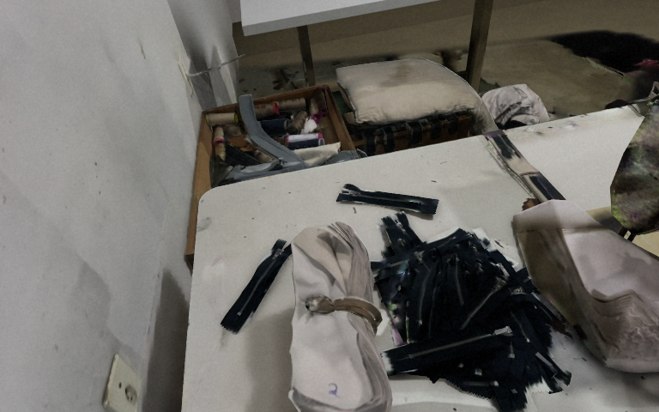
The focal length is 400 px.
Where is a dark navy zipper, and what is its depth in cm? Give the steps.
Position in the image: (444, 353)
Endpoints: (451, 333), (457, 360)
Size in pixels = √((457 − 451)² + (360 − 333)²) = 28 px
True size ≈ 3.0 cm
Depth = focal length × true size ÷ size in pixels = 400 × 3.0 ÷ 28 = 42.9 cm
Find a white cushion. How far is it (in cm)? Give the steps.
Position in the image: (420, 85)
Endpoints: (338, 88), (481, 99)
Size in pixels = √((481 − 338)² + (99 − 88)²) = 143 px
True size ≈ 45.1 cm
Depth = focal length × true size ÷ size in pixels = 400 × 45.1 ÷ 143 = 126.2 cm
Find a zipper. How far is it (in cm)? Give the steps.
Position in the image: (268, 272)
Endpoints: (228, 331), (283, 249)
Size in pixels = √((283 − 228)² + (331 − 249)²) = 99 px
True size ≈ 13.8 cm
Depth = focal length × true size ÷ size in pixels = 400 × 13.8 ÷ 99 = 55.8 cm
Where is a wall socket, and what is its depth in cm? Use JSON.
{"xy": [123, 387], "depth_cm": 53.8}
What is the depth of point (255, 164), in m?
1.207
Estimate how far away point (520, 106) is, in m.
1.789
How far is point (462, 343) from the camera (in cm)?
43.4
